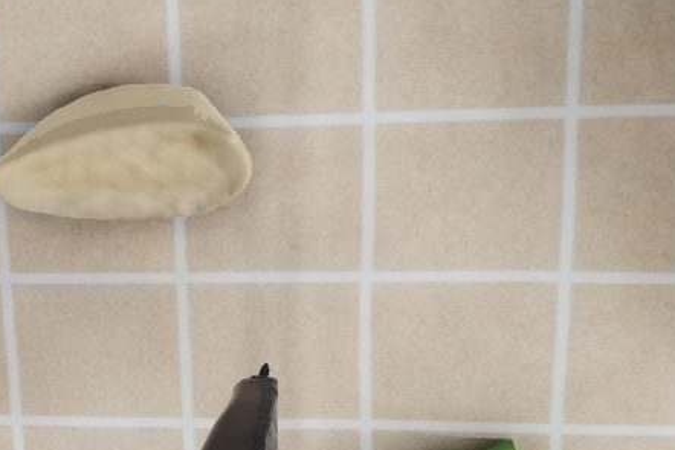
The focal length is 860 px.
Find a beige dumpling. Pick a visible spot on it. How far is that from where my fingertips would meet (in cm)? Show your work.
Where the fingertips would meet: pixel (568, 425), depth: about 12.2 cm
Beige dumpling: pixel (121, 153), depth: about 19.2 cm
Forward = object depth - fingertip depth = 19.2 - 12.2 = 7.0 cm
Right of the fingertips: about -7.4 cm
Down from the fingertips: about -4.9 cm
Distance = sqrt(forward^2 + right^2 + down^2) = sqrt(7.0^2 + (-7.4)^2 + (-4.9)^2) = 11.3 cm
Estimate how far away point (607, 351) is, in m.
0.210
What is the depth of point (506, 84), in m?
0.202
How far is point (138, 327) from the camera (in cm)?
22.4
